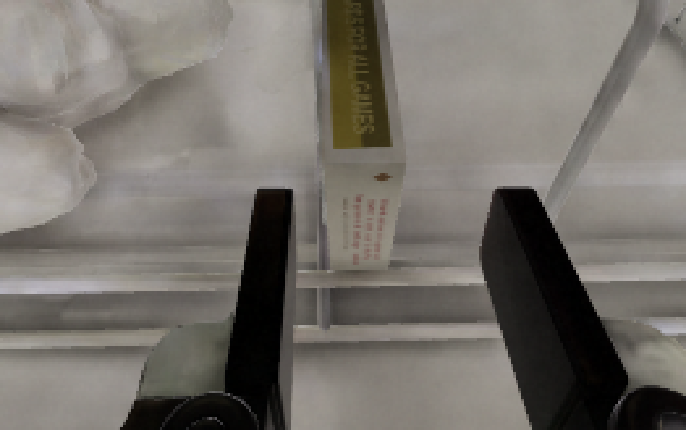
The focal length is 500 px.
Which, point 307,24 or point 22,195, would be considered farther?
point 307,24

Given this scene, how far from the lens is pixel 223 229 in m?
0.203

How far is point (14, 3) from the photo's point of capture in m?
0.151

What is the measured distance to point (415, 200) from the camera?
212 mm

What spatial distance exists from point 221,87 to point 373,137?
0.153 m

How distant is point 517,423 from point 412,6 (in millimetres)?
210

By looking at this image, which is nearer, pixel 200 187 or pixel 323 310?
pixel 323 310

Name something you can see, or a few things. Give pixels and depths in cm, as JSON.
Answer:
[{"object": "long carton", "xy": [360, 179], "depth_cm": 11.0}]

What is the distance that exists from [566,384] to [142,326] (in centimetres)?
14.0

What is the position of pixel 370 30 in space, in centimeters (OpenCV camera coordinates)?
(0.7, -4.9, 12.1)

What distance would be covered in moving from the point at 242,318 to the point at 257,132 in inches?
6.25

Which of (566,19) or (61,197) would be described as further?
(566,19)

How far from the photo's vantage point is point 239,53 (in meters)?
0.248

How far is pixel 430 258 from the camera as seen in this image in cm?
18.9

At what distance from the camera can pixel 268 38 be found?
10.03 inches

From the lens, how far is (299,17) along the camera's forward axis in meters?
0.265

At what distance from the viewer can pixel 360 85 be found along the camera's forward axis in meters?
0.113

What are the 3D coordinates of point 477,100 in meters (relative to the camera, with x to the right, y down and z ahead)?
(0.063, -0.058, 0.234)
